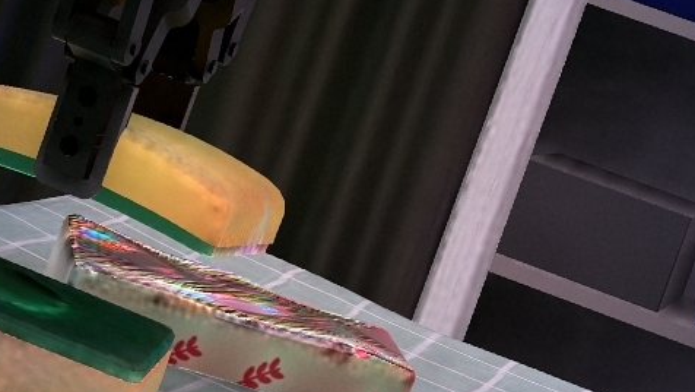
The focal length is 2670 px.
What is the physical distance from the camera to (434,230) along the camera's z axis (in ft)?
4.57

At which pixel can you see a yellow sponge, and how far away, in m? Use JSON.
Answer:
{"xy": [229, 204], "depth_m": 0.812}

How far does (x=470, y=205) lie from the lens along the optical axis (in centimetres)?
138.6

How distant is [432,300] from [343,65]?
13.2 cm

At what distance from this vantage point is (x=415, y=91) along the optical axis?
1376 millimetres

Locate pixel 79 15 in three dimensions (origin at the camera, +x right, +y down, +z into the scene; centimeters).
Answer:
(-7.9, -5.3, 78.8)

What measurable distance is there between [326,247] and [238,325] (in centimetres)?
39.0

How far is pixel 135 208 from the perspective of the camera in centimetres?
81.5

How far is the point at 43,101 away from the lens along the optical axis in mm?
821

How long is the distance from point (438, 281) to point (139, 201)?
1.928 ft

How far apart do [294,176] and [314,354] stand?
1.227 ft

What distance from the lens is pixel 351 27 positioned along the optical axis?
4.472 feet

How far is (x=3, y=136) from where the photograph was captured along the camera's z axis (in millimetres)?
822

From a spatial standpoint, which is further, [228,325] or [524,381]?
[524,381]

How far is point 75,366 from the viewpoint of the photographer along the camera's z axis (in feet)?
2.73

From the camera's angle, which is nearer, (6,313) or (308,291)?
(6,313)

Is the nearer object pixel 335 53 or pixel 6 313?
pixel 6 313

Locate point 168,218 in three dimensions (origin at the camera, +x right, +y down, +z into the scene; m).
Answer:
(-0.054, 0.007, 0.812)
